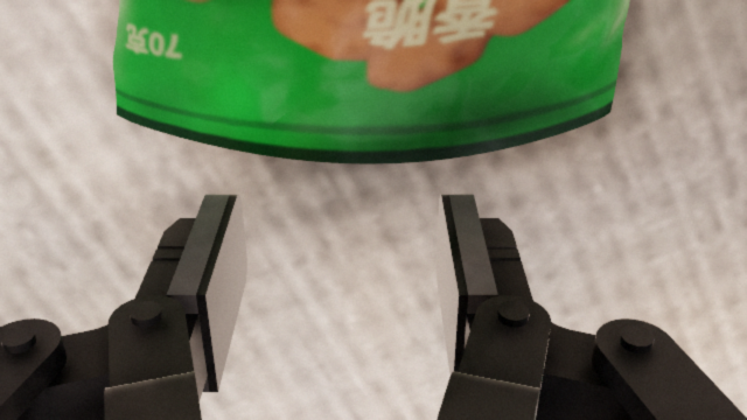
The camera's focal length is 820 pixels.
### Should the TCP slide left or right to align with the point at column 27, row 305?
Left, as far as I can tell.

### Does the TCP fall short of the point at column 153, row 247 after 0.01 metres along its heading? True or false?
true

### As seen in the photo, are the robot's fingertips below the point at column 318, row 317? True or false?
False.

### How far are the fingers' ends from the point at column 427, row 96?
I estimate 3.6 centimetres.

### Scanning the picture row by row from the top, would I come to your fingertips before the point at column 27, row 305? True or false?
True.

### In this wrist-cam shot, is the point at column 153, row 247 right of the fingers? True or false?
false

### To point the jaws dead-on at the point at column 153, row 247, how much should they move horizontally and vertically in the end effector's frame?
Go 4.7 centimetres to the left and 1.7 centimetres down.

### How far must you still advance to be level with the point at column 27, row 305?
2.3 centimetres in the pointing direction.

